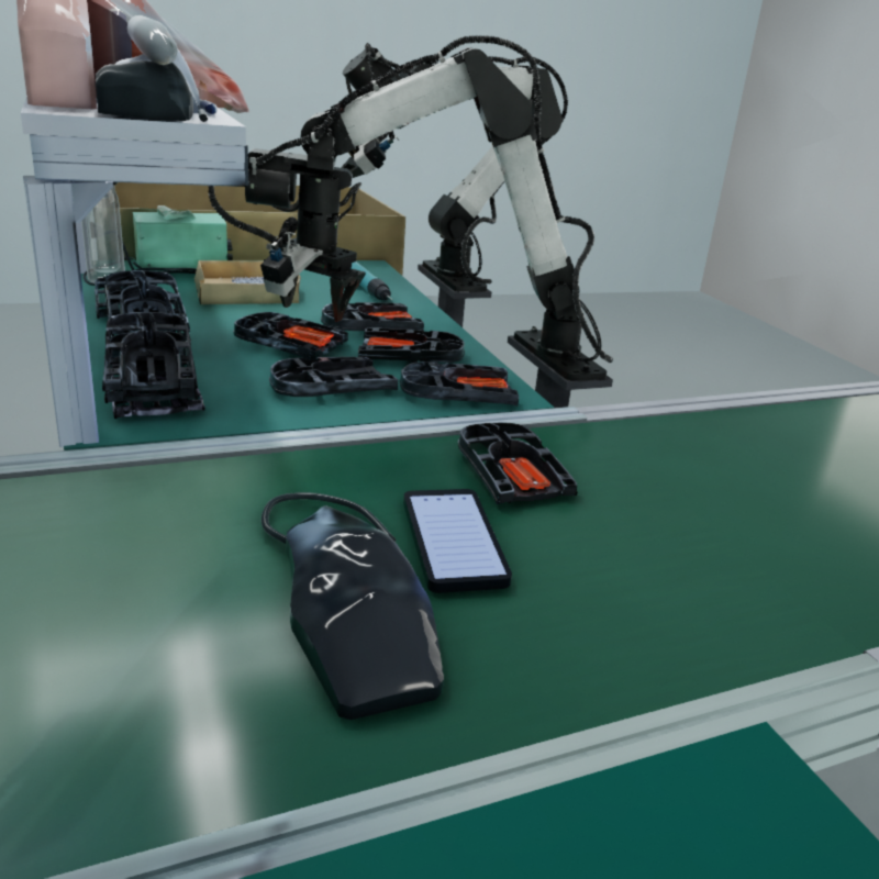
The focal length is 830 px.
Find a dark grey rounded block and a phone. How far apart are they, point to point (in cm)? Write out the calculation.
Dark grey rounded block: pixel (145, 97), depth ≈ 80.1 cm
Phone: pixel (467, 534), depth ≈ 82.9 cm
Gap in the image plane ≈ 52.8 cm
Depth gap = 82.9 - 80.1 = 2.8 cm
Distance = sqrt(gap in the image plane^2 + depth gap^2) = sqrt(52.8^2 + 2.8^2) = 52.9 cm
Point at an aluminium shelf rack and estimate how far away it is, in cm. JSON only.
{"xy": [217, 143], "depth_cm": 84.1}
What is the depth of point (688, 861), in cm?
52.2
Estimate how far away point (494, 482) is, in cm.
91.0
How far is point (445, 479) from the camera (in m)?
0.954
